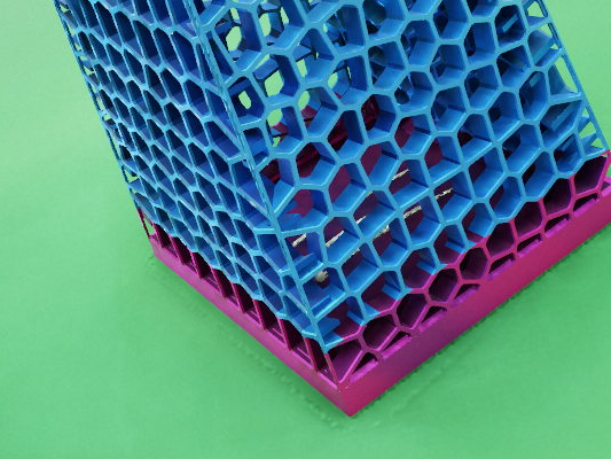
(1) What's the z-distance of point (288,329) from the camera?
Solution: 28.0 cm
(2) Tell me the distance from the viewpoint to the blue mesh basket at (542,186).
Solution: 28.7 cm
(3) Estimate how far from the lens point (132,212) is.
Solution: 39.0 cm
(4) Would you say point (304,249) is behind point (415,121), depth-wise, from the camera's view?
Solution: yep
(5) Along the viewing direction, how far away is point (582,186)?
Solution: 30.2 cm
